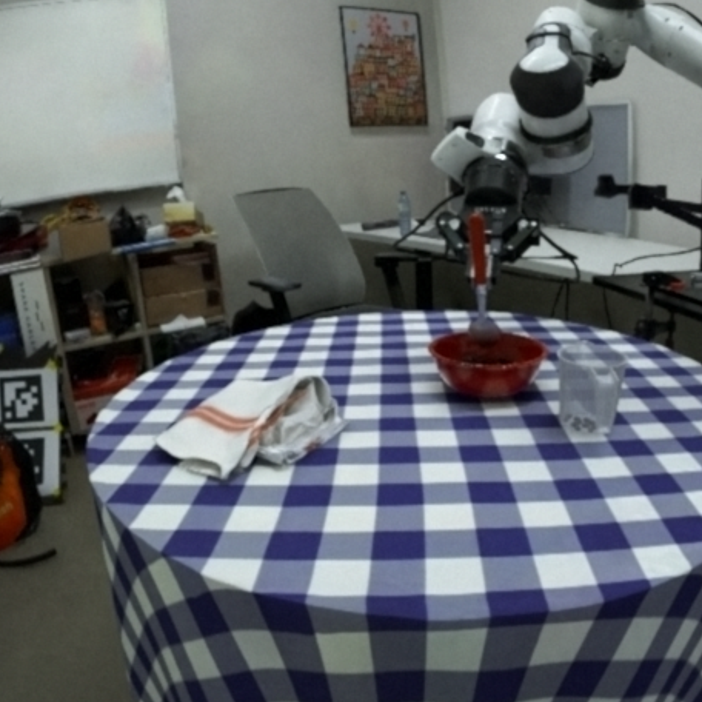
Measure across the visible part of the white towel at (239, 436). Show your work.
Real size ≈ 18.2 cm
Edges: (190, 469), (325, 381)
Size in the image = √((325 - 190)² + (469 - 381)²) = 161 px
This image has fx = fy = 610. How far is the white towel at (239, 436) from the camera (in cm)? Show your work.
Depth = focal length × real size / size in the image = 610 × 18.2 / 161 = 69.0 cm
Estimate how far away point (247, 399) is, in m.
0.725
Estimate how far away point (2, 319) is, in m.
2.109
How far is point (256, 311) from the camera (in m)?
2.447
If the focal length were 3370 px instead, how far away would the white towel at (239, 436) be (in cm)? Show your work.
Depth = focal length × real size / size in the image = 3370 × 18.2 / 161 = 381.0 cm
